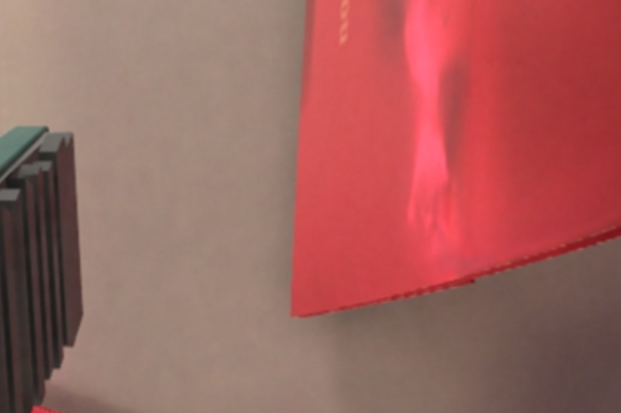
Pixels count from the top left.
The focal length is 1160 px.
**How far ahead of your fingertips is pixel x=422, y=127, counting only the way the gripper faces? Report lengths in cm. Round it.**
5cm.

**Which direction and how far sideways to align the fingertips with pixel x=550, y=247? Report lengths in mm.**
18mm right.

